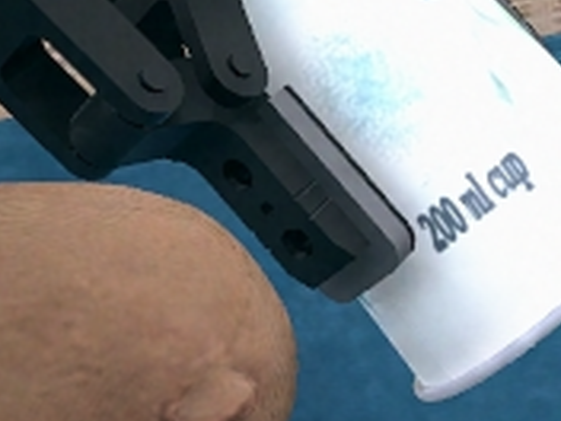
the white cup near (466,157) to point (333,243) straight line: 1.1 in
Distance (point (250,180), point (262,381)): 8.4 in
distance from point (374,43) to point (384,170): 0.9 in
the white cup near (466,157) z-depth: 9.9 in
